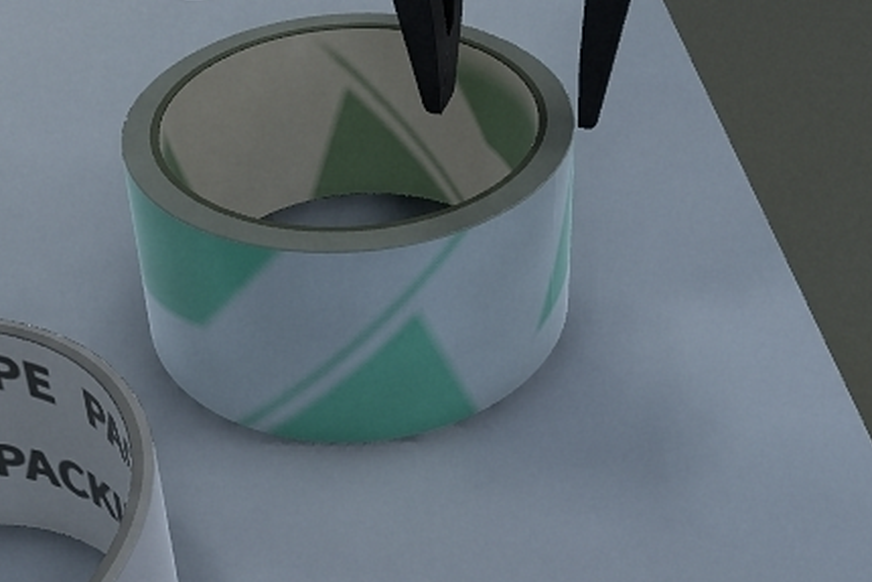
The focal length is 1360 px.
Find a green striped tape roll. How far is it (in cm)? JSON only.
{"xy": [378, 311], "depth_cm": 24.6}
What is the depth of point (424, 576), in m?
0.236
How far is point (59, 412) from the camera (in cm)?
22.4
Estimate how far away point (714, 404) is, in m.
0.272
